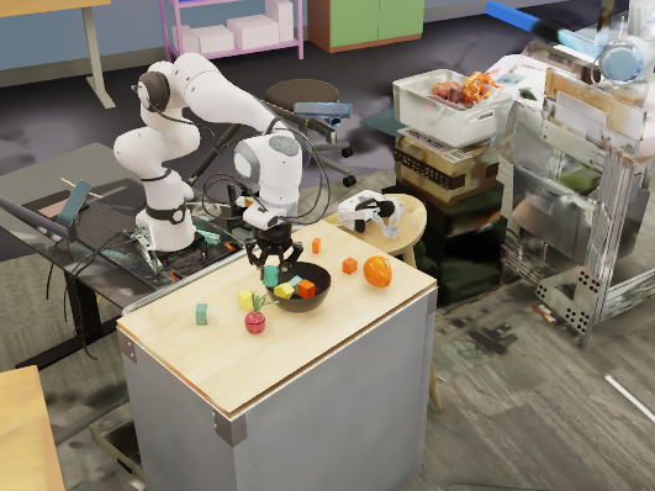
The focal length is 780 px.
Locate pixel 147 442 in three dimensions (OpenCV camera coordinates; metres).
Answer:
(-0.487, 0.532, 2.111)

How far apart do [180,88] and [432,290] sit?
83.4 cm

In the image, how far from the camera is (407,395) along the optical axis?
221.2 cm

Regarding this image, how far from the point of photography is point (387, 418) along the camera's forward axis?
7.158 feet

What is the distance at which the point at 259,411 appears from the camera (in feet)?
5.697

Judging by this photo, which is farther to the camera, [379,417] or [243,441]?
[379,417]

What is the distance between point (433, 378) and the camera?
2871 millimetres

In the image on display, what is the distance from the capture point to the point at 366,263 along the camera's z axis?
203.5 cm

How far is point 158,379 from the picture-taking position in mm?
1881

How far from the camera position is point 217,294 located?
203.3 cm

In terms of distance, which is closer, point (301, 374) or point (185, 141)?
point (301, 374)

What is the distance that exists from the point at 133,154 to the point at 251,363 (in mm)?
756

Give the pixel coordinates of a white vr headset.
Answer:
(379,209)

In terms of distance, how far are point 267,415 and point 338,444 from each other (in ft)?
1.162

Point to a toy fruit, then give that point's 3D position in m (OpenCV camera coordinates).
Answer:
(375, 264), at (0.125, 0.050, 2.019)

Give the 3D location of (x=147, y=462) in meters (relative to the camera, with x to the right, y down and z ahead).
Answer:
(-0.502, 0.603, 2.174)

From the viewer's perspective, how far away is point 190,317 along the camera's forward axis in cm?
194.9

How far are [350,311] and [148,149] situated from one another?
2.486 feet

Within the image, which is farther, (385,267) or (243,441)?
(385,267)
